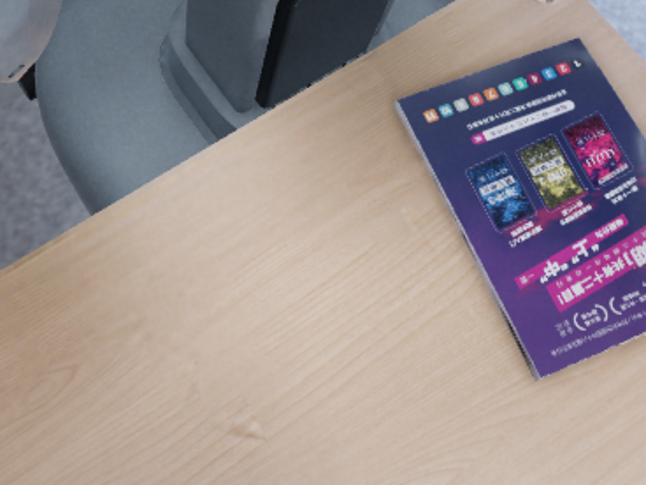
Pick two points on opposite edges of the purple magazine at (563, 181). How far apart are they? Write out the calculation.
True size: about 26.0 cm
Opposite edges: (503, 63), (642, 335)
Size in pixels = sqrt((642 - 503)^2 + (335 - 63)^2) = 305 px
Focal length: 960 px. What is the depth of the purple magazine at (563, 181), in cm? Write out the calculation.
Depth = focal length * true size / size in pixels = 960 * 26.0 / 305 = 81.8 cm
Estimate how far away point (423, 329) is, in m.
0.76
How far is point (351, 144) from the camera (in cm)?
82.5
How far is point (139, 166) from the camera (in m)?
1.14
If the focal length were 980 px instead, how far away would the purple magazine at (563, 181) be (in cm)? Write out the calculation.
Depth = focal length * true size / size in pixels = 980 * 26.0 / 305 = 83.5 cm
